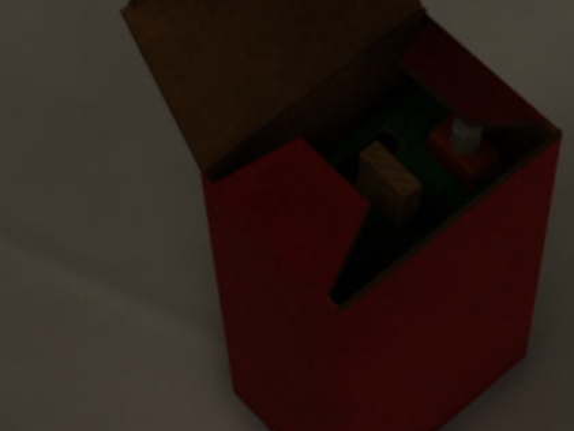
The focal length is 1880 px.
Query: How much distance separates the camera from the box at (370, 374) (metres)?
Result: 0.630 meters
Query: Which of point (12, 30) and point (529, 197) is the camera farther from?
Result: point (12, 30)
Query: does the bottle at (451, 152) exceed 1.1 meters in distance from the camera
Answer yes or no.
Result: no
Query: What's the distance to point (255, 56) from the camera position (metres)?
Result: 0.597 meters
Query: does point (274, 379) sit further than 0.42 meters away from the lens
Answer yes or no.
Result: yes
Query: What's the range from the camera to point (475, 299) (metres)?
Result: 0.654 meters
